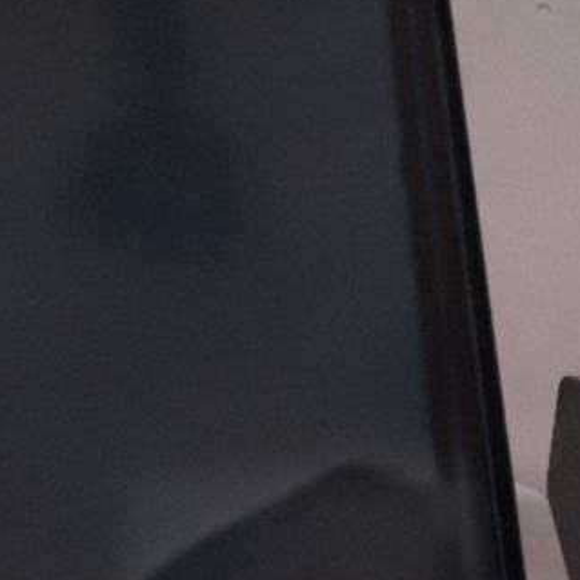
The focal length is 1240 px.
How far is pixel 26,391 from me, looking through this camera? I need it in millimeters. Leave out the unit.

143

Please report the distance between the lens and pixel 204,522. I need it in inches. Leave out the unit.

5.5

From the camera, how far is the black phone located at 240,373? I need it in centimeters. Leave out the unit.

14.6

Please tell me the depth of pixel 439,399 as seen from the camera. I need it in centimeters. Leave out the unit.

14.7

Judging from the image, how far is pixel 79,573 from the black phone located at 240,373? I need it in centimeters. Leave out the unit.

2.9

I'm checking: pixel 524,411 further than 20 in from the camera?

Nope.

